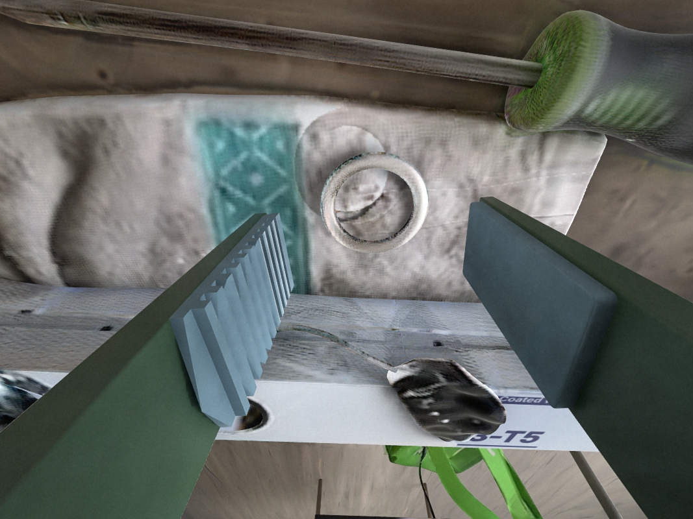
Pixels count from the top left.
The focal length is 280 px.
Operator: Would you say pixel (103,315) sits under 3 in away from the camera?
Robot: no
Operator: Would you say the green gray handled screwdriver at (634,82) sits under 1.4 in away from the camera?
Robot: no
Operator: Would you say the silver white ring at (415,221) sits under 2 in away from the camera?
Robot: no
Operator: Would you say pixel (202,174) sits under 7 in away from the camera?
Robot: yes
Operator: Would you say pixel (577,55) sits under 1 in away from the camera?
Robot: no
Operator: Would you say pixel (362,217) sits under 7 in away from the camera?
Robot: yes
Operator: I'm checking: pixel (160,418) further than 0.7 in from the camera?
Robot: yes
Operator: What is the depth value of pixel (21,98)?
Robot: Depth: 3.8 in.
